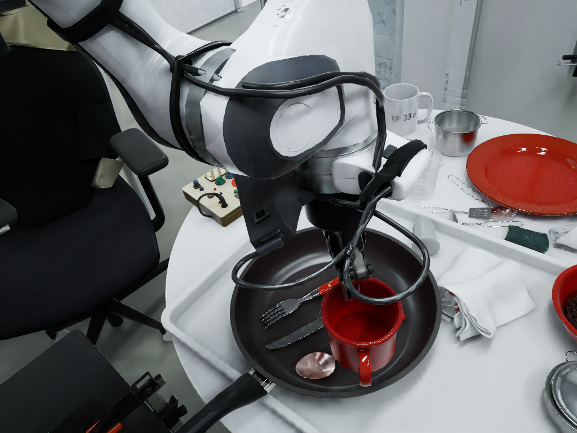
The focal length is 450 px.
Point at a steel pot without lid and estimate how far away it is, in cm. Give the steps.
Position in the image: (462, 135)
Endpoints: (433, 120), (476, 142)
Apparent span = sqrt((476 - 433)**2 + (142 - 120)**2) = 48 px
Real span ~ 10.1 cm
Distance = focal length * real span / apparent span = 450 * 10.1 / 48 = 94.7 cm
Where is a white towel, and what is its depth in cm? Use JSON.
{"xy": [487, 298], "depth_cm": 64.5}
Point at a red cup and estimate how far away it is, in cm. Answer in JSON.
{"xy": [371, 336], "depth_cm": 56.7}
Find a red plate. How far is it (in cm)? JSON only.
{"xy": [497, 165], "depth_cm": 93.9}
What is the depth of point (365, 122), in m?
0.391
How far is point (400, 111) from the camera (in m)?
1.020
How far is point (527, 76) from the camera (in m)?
1.678
